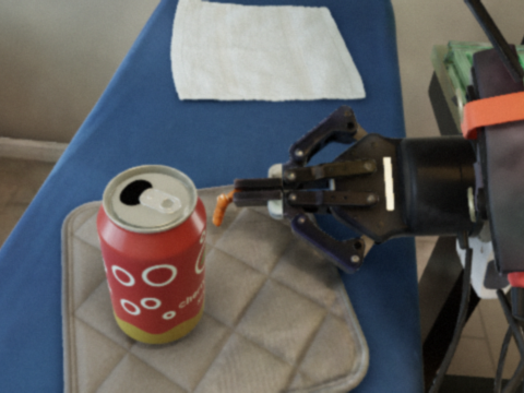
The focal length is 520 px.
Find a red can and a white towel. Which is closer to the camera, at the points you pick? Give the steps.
Red can: pixel (154, 254), depth ~ 28.2 cm
White towel: pixel (316, 66), depth ~ 64.4 cm
Depths: 28.2 < 64.4
Closer: red can
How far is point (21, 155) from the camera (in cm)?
184.8
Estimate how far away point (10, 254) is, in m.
0.419
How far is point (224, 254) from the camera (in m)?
0.419
